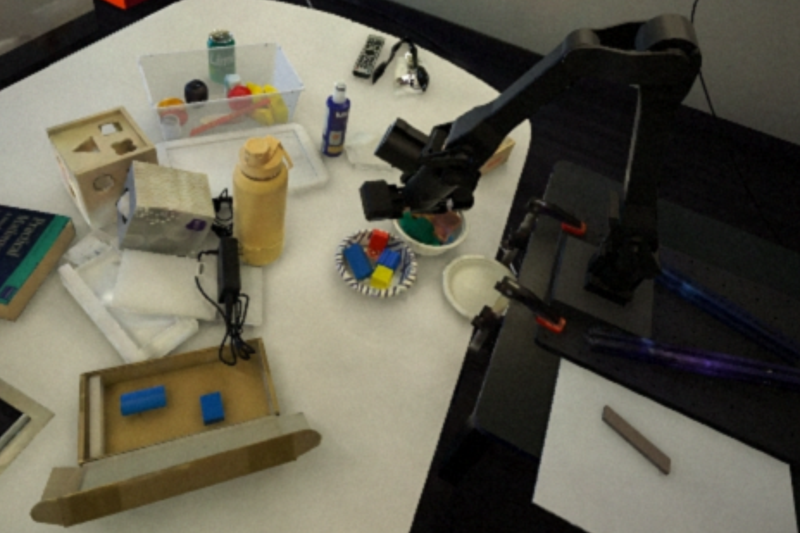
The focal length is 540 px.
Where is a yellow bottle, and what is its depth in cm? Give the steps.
Pixel: (266, 218)
Edges: (232, 213), (286, 213)
Apparent span = 286 - 232 = 54 px
Real span ~ 8.9 cm
Depth = focal length * real span / apparent span = 540 * 8.9 / 54 = 89.0 cm
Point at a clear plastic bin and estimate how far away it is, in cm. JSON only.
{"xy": [187, 118], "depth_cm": 112.3}
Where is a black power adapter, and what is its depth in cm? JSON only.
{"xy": [230, 282], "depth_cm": 86.9}
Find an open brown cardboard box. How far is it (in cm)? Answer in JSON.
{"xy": [112, 447], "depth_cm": 73.8}
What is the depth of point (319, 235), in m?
1.049
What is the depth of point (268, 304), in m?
0.928
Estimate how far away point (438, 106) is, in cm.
140.3
